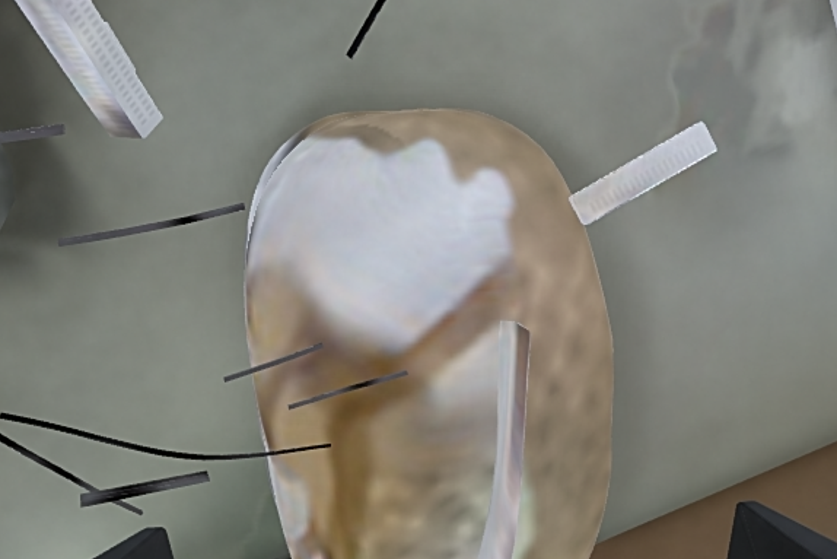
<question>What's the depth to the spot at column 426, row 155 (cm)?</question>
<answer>Estimated at 16.3cm.</answer>
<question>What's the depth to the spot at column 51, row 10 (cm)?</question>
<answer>Estimated at 8.5cm.</answer>
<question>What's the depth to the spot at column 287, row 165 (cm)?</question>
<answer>Estimated at 16.6cm.</answer>
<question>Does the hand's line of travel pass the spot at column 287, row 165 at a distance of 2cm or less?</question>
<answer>Nope.</answer>
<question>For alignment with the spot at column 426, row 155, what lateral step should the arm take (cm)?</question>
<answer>Just about 0.5cm left.</answer>
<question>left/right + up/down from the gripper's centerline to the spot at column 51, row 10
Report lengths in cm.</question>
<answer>Approximately 4.8cm left and 7.8cm up.</answer>
